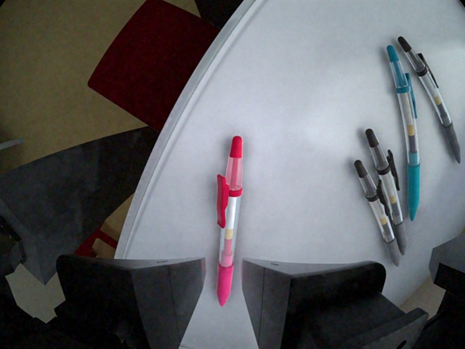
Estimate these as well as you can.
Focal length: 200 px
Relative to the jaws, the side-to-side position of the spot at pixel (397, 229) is 15 centimeters to the right.
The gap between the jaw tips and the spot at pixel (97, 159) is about 41 centimeters.
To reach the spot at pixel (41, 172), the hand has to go left.
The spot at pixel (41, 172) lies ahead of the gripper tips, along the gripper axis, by 12 centimeters.
